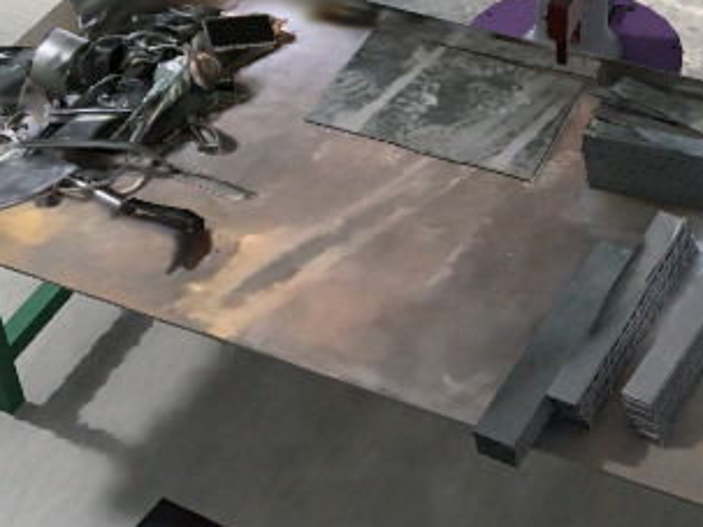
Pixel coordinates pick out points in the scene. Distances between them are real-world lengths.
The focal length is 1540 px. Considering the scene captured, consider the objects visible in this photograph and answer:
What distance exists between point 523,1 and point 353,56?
3.009 feet

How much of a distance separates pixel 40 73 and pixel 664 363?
1.441 metres

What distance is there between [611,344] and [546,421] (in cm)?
16.3

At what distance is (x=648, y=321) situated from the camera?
264.0 cm

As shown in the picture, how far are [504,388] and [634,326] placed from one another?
284mm

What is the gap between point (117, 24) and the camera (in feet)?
10.927

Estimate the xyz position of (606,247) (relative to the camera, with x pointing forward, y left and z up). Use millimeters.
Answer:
(2662, -440, 28)

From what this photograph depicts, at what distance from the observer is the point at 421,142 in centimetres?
303.9

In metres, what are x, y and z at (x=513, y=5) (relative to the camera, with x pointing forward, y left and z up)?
(4.008, -0.424, 0.672)

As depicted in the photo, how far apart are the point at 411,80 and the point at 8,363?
1.077 meters

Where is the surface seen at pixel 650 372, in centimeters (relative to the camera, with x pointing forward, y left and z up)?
(248.7, -48.1, -17.5)

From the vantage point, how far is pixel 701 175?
280.0 cm

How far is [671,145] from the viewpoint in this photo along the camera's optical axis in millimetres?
2796

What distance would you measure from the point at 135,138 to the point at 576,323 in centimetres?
100.2

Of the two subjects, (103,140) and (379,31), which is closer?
(103,140)

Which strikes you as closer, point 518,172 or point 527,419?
point 527,419

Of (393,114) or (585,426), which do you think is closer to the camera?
(585,426)

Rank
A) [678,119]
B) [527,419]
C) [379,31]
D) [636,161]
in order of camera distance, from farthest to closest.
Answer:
[379,31] > [678,119] > [636,161] > [527,419]

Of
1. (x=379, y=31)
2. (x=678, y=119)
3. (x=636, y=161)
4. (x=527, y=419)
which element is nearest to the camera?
(x=527, y=419)

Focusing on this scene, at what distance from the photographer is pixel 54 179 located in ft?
9.908

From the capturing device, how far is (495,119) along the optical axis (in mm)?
3079

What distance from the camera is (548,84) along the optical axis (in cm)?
315.2

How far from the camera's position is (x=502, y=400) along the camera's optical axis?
2425mm
